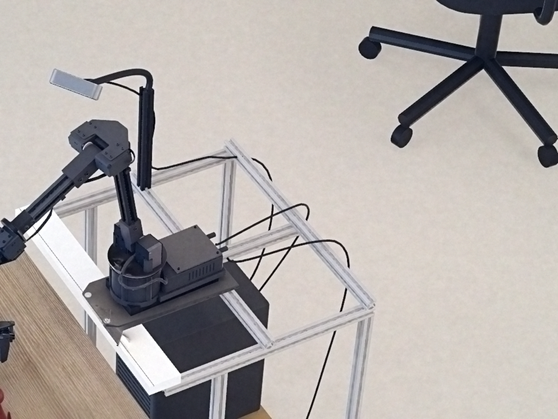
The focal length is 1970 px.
Query: For the log: distance between the surface at (89,411) and the surface at (18,377), in m? Digits only.
Result: 0.14
Query: What's the depth of the surface at (206,267) in this frame, in m? Digits only.
Result: 3.41
Query: How far from the camera would you say the surface at (125,384) is, in m? Digits only.
Result: 3.88
Query: Give the depth of the surface at (96,349) relative to the camera. Give it in m. Digits only.
Result: 3.31
Query: How distant is the surface at (96,92) from the surface at (206,267), in m? Digits only.
Result: 0.37
